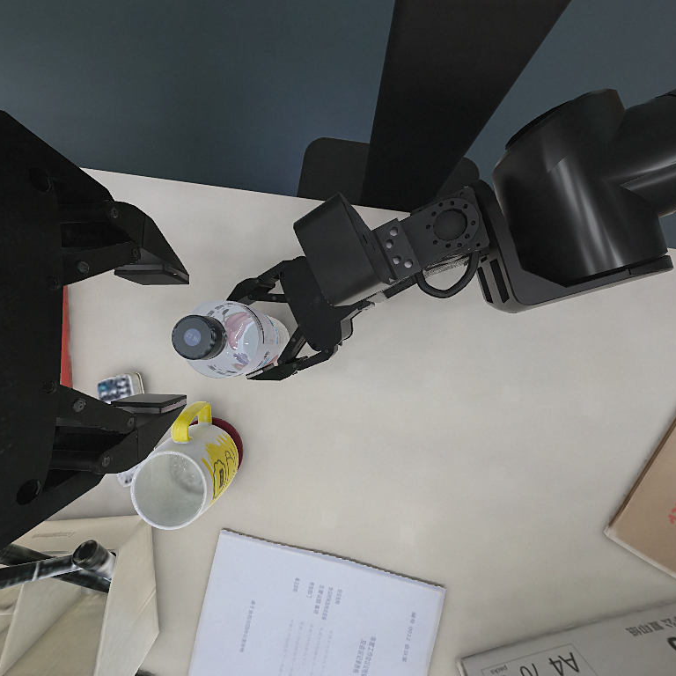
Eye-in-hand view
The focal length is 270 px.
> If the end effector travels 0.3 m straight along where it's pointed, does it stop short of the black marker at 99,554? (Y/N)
N
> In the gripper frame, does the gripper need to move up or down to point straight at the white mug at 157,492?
down
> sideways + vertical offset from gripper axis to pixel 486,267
0.220 m to the right / 0.061 m up
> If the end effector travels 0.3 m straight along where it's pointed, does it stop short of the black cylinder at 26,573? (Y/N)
N
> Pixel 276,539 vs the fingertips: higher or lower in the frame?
lower
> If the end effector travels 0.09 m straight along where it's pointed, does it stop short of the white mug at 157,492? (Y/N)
Y
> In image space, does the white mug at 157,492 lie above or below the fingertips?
below
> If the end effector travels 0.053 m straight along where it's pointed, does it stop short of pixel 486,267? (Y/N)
Y
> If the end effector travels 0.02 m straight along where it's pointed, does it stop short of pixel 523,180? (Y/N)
Y
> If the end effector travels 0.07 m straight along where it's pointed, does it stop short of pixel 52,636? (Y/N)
Y
